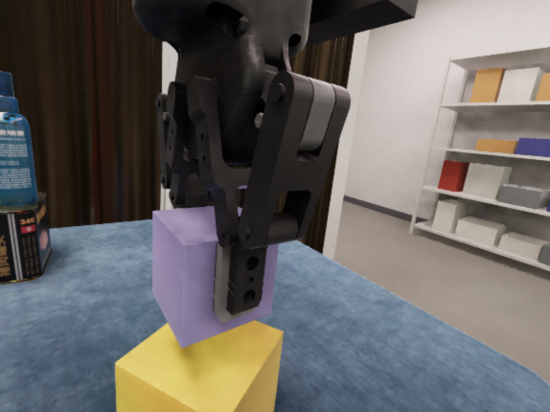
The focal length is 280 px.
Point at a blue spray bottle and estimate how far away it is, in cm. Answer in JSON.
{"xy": [16, 179], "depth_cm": 31.7}
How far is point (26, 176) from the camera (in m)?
0.324
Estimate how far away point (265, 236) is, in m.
0.095
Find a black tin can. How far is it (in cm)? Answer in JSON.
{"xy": [19, 228], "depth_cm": 30.9}
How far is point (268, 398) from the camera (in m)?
0.178
